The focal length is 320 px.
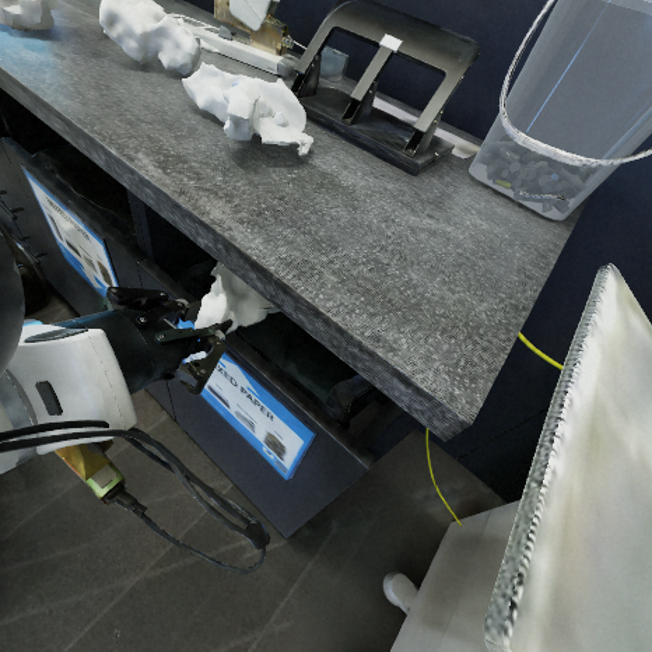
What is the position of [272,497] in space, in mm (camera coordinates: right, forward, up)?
(-127, 675, -385)

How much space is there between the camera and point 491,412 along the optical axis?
99.2cm

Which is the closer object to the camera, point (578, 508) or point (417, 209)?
point (578, 508)

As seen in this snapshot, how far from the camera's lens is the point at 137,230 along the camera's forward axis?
471 millimetres

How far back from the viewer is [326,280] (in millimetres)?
286

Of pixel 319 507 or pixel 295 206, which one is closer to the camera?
pixel 295 206

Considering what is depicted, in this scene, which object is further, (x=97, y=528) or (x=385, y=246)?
(x=97, y=528)

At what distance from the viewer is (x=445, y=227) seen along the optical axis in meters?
0.408

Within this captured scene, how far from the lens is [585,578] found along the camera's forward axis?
120 millimetres

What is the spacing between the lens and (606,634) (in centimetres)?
11.6

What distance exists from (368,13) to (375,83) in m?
0.107

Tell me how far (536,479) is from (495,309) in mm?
218

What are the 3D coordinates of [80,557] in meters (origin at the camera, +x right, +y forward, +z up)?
(-0.619, 0.702, -0.581)

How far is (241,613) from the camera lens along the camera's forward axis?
2.392ft

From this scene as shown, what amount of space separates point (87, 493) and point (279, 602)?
593 mm

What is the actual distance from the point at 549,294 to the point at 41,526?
1.343 m

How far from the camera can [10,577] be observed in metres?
0.642
